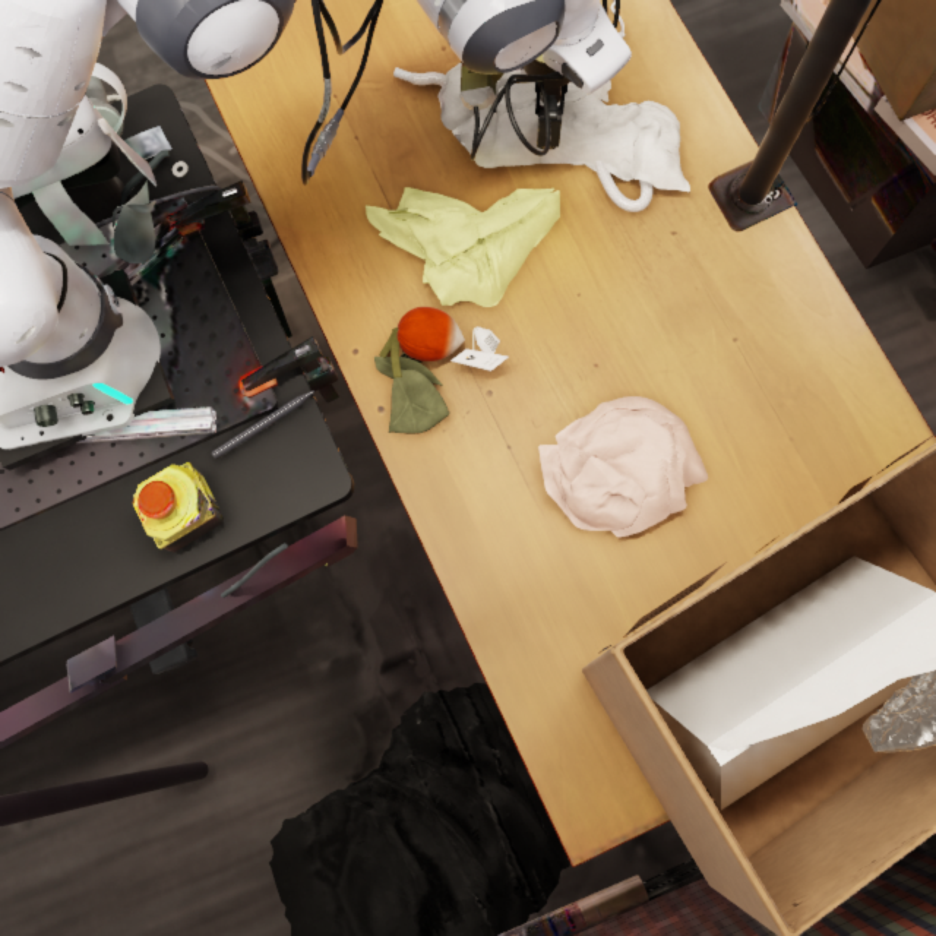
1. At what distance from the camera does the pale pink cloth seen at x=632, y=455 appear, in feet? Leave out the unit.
3.9
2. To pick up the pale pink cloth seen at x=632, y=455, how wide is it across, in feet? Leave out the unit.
0.6
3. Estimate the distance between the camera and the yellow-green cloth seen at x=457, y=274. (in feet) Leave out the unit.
4.2
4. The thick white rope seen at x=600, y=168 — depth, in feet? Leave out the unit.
4.3
